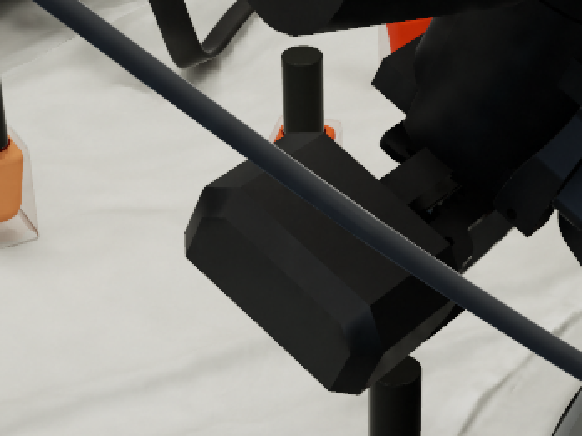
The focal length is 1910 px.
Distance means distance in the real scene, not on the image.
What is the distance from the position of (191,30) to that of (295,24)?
480 millimetres

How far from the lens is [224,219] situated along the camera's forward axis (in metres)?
0.465

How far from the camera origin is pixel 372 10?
15.76 inches

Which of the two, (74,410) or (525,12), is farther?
(74,410)

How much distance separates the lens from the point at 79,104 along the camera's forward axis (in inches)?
34.96

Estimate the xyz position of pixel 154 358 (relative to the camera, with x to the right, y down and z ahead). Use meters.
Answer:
(-0.052, 0.054, 0.730)

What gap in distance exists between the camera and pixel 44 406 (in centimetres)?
70.0

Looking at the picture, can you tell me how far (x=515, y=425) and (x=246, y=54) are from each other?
1.019 ft

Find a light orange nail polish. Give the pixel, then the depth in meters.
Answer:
(12,216), 0.785 meters

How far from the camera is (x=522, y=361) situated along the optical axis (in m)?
0.717

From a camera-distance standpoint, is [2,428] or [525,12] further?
[2,428]

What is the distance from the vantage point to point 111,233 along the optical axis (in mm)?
799

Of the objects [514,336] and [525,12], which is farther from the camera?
[525,12]

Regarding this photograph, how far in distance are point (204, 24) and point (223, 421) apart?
31.8cm

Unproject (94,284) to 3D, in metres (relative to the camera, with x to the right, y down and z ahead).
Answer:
(-0.079, 0.027, 0.774)

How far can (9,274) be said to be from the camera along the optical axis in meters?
0.781

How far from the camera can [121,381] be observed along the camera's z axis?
2.334 ft

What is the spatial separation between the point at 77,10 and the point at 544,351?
7.4 cm
